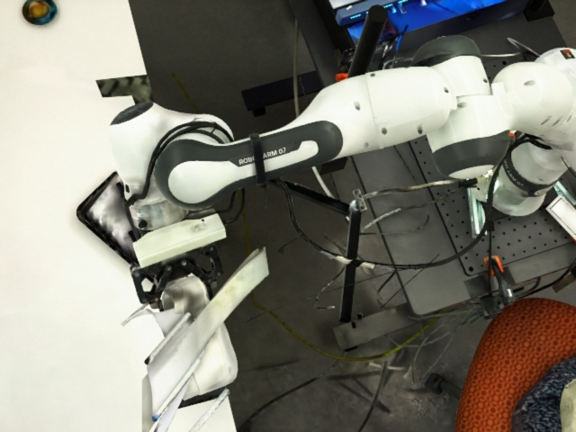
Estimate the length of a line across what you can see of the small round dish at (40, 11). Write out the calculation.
Real size ≈ 7.2 cm
Edge pixels: (22, 12), (56, 12)
Size in the image = 56 - 22 = 34 px
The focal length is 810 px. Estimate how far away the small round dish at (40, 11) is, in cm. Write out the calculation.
Distance = focal length × real size / size in the image = 810 × 7.2 / 34 = 171.5 cm
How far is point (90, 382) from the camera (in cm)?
151.3
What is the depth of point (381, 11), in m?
1.291
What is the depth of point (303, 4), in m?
1.893
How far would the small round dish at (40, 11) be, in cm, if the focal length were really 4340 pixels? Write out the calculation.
Distance = focal length × real size / size in the image = 4340 × 7.2 / 34 = 919.1 cm
